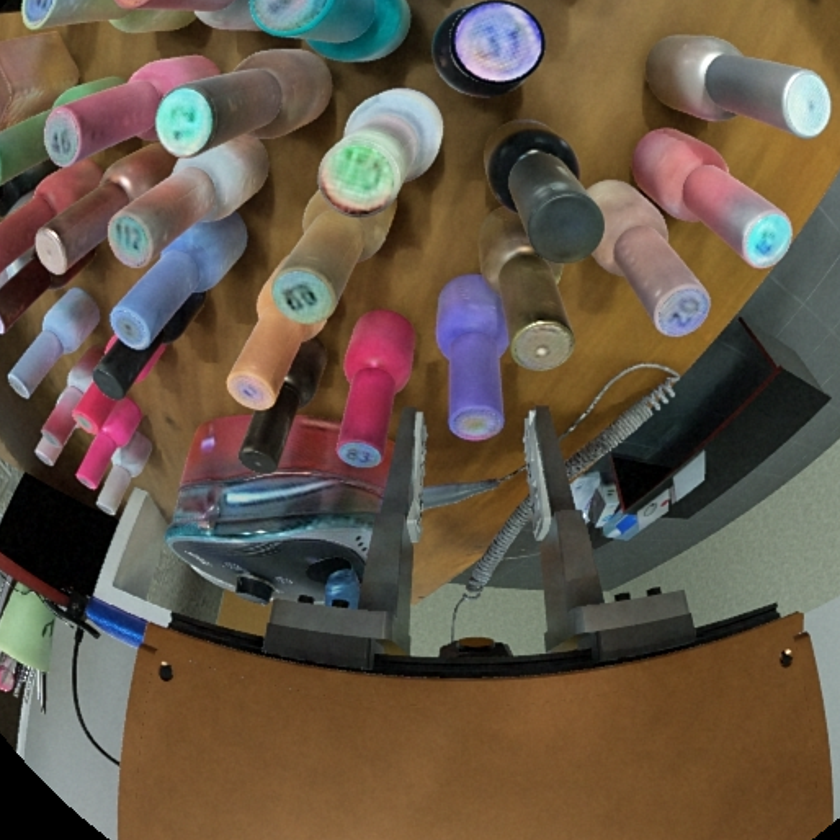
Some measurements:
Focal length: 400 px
1. Is the silver nail polish bottle at (669, 58) leftward or rightward of the gripper?
Right.
2. Which is nearer the gripper: pixel (206, 28), or pixel (348, 311)?
Pixel (348, 311).
3. find the forward offset of the silver nail polish bottle at (669, 58) from the fingertips along the gripper's axis
I need it in cm.
5.6 cm.
